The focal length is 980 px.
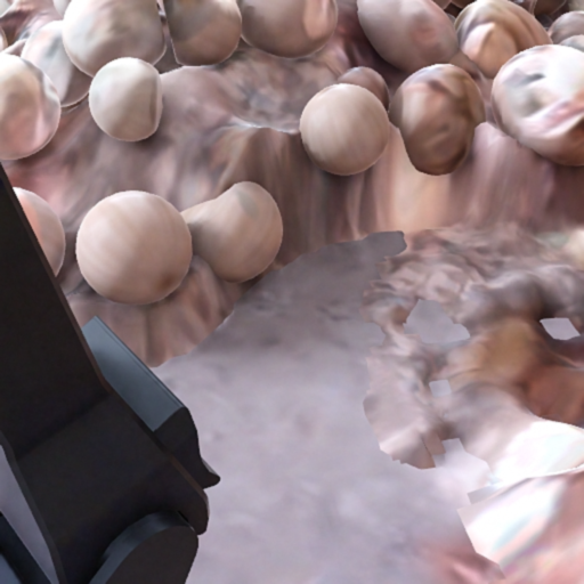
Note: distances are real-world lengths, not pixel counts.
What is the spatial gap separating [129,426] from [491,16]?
530 millimetres

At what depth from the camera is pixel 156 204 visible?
0.550 metres

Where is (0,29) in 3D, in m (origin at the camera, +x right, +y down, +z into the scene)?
(-0.224, -0.202, 0.751)

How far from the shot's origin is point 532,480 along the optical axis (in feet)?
1.526

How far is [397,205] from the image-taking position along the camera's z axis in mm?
683

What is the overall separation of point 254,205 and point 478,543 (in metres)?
0.236

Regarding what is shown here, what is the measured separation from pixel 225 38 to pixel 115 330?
0.212m

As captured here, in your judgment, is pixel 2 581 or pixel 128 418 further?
pixel 2 581

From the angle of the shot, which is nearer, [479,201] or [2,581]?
[2,581]

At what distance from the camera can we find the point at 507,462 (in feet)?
1.663

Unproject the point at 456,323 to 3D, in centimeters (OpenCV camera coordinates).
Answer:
(10.3, 2.0, 60.8)

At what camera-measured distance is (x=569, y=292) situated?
0.627 m

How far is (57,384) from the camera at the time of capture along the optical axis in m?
0.278

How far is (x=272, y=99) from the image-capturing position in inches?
26.01

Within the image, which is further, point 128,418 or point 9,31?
point 9,31

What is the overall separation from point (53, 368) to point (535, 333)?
0.388 metres

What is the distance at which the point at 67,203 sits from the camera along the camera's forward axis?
0.614 metres
